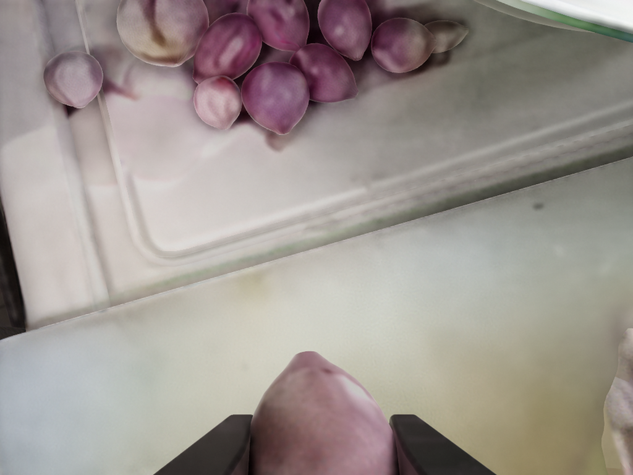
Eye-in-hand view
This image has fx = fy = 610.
> what is distance of the whole shallot at (x=347, y=33) to the camera
(in centimetres) Digits only.
23.6
> what is distance of the spot at (x=621, y=209) to the camera
(in centimetres) Digits only.
22.1
> what is distance of the spot at (x=290, y=270) to the camera
(in centimetres) Digits only.
21.7
> what is distance of the spot at (x=123, y=341) to the camera
(in centimetres) Digits only.
21.3
> what is distance of the spot at (x=380, y=303) to the camera
(in centimetres) Digits only.
21.4
> what is distance of the spot at (x=539, y=177) to the camera
(in centimetres) Digits only.
24.4
> Checking: how far is the spot at (x=123, y=341) from the whole shallot at (x=347, y=33) (centimetres)? Digits only.
14.2
